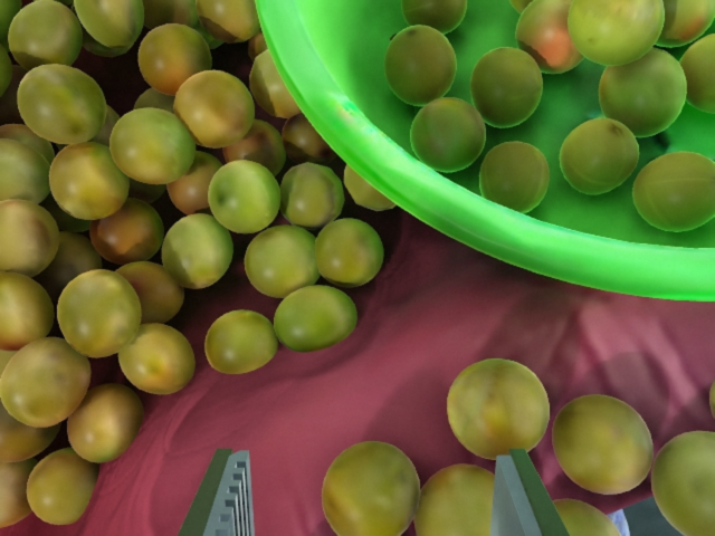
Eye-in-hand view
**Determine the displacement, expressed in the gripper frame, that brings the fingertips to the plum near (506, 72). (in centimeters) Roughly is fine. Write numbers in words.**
six centimetres to the right, nine centimetres up, fifteen centimetres forward

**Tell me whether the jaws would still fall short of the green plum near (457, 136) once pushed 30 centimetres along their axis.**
no

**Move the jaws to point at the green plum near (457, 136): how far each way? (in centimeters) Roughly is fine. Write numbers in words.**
four centimetres to the right, six centimetres up

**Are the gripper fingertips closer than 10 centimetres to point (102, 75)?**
no

